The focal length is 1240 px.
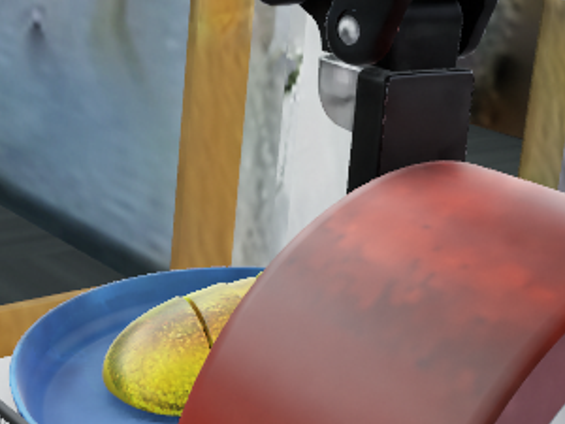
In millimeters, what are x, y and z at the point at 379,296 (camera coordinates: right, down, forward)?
(13, 12, 171)

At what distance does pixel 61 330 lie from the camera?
57.7 cm

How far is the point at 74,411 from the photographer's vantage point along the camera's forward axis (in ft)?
1.72

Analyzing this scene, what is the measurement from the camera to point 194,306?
0.56 meters

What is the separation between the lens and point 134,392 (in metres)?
0.52

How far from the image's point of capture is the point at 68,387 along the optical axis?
544 mm

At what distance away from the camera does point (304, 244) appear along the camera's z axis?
0.608ft

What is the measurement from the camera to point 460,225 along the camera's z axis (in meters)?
0.18

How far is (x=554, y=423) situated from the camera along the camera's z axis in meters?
0.24

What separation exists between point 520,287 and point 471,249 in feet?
0.04

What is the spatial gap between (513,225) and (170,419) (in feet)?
1.20

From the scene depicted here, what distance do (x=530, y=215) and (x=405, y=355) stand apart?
0.03 metres

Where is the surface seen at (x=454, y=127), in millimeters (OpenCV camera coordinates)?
(29, -14, 207)

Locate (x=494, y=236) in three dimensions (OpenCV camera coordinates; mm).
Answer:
(30, 3, 174)

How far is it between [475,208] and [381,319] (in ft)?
0.08

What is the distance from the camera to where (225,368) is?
7.05 inches
